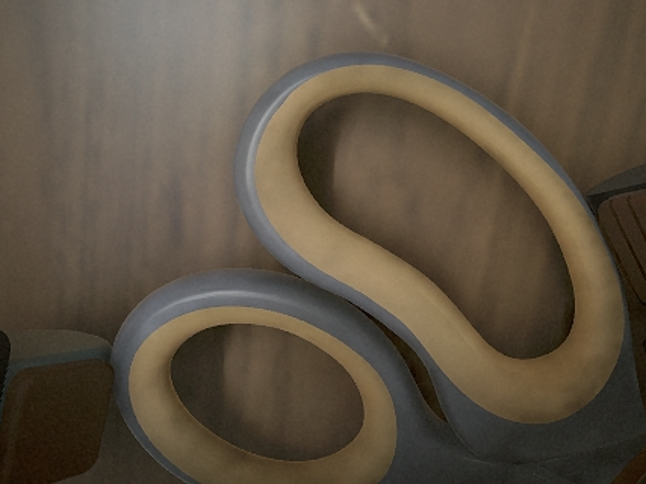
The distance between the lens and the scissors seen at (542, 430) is 11 cm.
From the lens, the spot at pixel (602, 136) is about 12 cm away.
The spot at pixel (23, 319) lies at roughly 14 cm from the camera.
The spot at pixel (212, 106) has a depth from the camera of 12 cm.
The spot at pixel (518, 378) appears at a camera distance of 11 cm.
